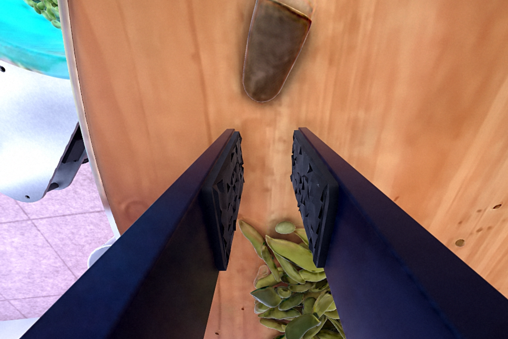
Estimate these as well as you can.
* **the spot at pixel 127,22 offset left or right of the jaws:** 6.6cm left
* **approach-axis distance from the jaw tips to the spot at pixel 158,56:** 3.2cm
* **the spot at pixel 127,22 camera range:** 9.0cm
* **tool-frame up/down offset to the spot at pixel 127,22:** 5.6cm up
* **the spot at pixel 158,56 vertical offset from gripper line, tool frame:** 4.2cm up
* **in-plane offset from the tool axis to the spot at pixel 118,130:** 8.6cm left, then 0.6cm up
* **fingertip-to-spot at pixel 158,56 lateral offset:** 5.4cm left
